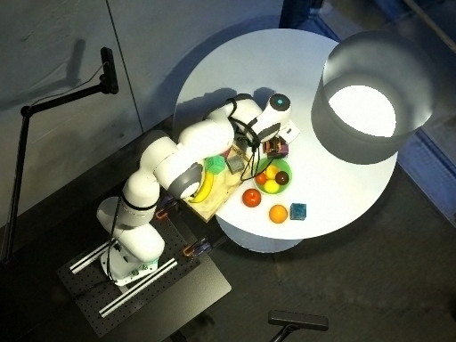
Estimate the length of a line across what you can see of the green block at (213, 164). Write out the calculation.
Physical size ~ 7.5 cm
Edge pixels: (205, 164), (225, 164)
Apparent size = 225 - 205 = 20 px
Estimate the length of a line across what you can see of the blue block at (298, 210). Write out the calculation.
Physical size ~ 6.4 cm
Edge pixels: (298, 203), (298, 219)
Apparent size = 219 - 203 = 16 px
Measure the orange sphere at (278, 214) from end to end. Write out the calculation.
Physical size ~ 7.2 cm
Edge pixels: (278, 204), (278, 223)
Apparent size = 223 - 204 = 19 px
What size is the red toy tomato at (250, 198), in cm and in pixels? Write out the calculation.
Physical size ~ 7.1 cm
Edge pixels: (244, 204), (258, 191)
Apparent size = sqrt((258 - 244)**2 + (204 - 191)**2) = 19 px
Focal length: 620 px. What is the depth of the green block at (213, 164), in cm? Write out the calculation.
Depth = focal length * physical size / apparent size = 620 * 7.5 / 20 = 232.5 cm
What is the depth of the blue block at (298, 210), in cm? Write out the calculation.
Depth = focal length * physical size / apparent size = 620 * 6.4 / 16 = 248.0 cm
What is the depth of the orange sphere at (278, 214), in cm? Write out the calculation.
Depth = focal length * physical size / apparent size = 620 * 7.2 / 19 = 234.9 cm
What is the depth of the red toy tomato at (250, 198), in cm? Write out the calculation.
Depth = focal length * physical size / apparent size = 620 * 7.1 / 19 = 231.7 cm
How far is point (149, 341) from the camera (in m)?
2.237
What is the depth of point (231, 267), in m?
3.364
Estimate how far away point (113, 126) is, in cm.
326.2
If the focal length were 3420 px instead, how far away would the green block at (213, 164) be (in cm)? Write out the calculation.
Depth = focal length * physical size / apparent size = 3420 * 7.5 / 20 = 1282.5 cm
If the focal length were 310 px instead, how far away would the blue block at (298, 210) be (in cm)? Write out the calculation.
Depth = focal length * physical size / apparent size = 310 * 6.4 / 16 = 124.0 cm
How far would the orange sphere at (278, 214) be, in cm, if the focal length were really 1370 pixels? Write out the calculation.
Depth = focal length * physical size / apparent size = 1370 * 7.2 / 19 = 519.2 cm
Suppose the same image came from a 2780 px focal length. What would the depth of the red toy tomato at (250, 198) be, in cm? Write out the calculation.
Depth = focal length * physical size / apparent size = 2780 * 7.1 / 19 = 1038.8 cm
